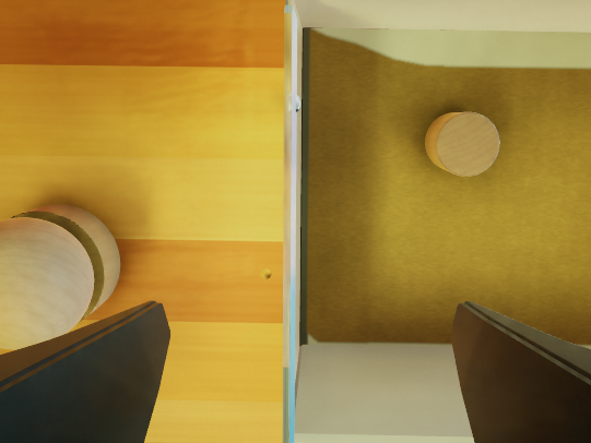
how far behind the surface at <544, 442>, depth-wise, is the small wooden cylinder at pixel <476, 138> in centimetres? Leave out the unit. 18.1
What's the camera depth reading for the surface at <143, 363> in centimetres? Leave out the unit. 11.3
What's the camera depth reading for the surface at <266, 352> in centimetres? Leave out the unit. 21.9
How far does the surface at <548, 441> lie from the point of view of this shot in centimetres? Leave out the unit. 7.9
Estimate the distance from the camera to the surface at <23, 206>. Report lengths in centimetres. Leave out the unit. 21.4
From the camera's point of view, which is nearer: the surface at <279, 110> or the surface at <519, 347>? surface at <519, 347>
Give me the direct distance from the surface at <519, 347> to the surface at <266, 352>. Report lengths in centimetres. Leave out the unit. 14.1
